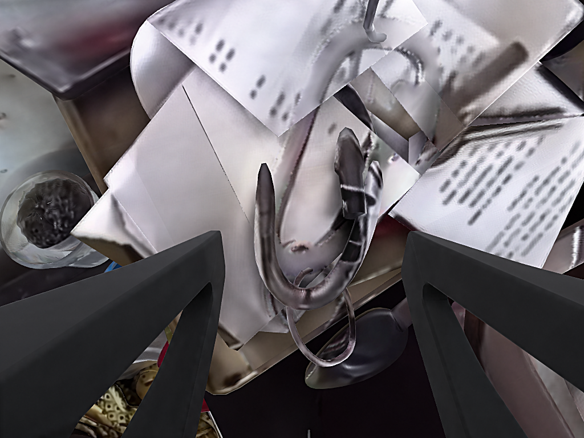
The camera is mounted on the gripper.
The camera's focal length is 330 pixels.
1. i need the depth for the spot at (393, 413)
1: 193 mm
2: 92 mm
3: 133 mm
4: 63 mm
1
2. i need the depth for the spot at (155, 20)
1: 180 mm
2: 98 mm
2
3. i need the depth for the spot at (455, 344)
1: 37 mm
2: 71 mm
2
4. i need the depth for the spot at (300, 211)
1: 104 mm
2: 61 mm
1
